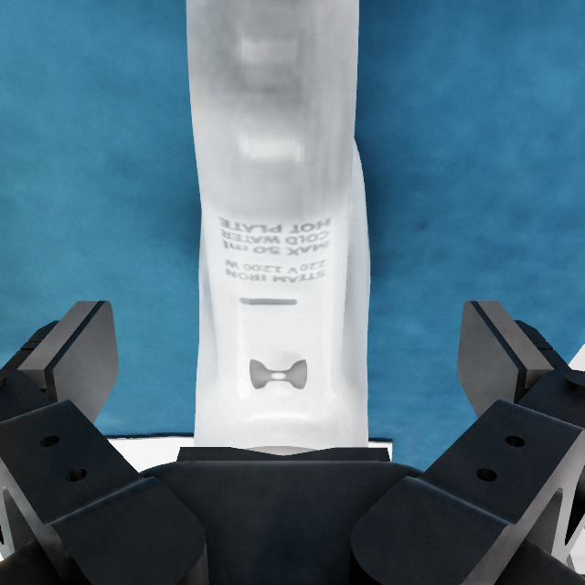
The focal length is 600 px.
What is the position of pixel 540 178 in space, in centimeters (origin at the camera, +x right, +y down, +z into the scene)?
(8.9, -4.1, 21.5)

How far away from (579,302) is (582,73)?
0.110m

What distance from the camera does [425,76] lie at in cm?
18.7

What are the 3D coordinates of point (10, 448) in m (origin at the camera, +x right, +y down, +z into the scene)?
(-0.037, 0.020, 0.078)

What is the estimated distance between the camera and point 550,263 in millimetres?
245

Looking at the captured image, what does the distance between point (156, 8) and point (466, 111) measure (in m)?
0.101

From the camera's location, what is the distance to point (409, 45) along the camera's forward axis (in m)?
0.180

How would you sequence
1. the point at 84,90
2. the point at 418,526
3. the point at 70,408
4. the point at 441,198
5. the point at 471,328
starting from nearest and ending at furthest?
the point at 418,526 < the point at 70,408 < the point at 471,328 < the point at 84,90 < the point at 441,198

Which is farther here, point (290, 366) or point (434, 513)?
point (290, 366)

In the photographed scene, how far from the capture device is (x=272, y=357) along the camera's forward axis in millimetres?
145

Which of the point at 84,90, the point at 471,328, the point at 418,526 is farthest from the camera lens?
the point at 84,90

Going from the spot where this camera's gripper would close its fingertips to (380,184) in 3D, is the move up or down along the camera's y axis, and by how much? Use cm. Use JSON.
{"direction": "up", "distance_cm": 4.8}

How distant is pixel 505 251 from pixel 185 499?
0.640ft

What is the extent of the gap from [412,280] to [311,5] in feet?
0.581

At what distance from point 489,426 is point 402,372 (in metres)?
0.219

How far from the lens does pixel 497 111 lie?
196 millimetres

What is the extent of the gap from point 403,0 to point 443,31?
0.016 m

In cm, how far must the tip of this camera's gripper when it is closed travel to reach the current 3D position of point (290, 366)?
1.1

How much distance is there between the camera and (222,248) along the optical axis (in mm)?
117

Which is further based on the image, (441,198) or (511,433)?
(441,198)

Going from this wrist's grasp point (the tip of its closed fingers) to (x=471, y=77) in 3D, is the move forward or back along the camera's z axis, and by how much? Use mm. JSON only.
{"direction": "forward", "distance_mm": 33}

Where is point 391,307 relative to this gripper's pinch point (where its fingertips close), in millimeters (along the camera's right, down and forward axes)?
(45, -2, 110)

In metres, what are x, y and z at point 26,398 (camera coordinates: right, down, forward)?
(-0.044, 0.018, 0.099)

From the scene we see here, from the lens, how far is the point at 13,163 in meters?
0.210

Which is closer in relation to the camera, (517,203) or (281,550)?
(281,550)

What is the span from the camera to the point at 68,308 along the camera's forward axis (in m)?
0.265

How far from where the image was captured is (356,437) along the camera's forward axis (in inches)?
7.16
